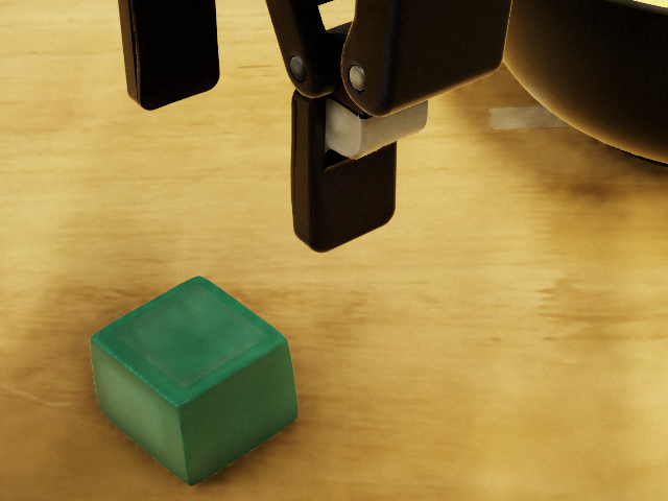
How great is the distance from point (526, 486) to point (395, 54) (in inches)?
4.82

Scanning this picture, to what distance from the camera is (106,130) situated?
45.1cm

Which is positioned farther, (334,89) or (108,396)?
(108,396)

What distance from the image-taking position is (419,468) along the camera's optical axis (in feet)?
1.091

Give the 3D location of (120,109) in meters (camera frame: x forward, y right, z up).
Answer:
(0.461, -0.066, 0.044)

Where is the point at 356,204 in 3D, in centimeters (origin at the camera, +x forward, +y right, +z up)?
(29.8, 0.5, 0.9)

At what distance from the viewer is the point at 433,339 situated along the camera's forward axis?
36.8cm

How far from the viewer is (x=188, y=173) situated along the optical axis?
1.413ft

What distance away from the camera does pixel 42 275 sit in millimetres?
393

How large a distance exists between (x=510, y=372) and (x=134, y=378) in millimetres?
92

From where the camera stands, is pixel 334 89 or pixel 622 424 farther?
pixel 622 424

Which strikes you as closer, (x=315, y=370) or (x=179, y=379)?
(x=179, y=379)

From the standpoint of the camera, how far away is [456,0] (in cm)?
24.6

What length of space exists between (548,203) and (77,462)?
15.5 cm

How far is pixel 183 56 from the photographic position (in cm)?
34.3

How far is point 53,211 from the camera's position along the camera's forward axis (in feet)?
1.367

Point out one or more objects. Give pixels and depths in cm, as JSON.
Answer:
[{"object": "green block", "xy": [207, 387], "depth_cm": 32.1}]

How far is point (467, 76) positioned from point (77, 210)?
185 millimetres
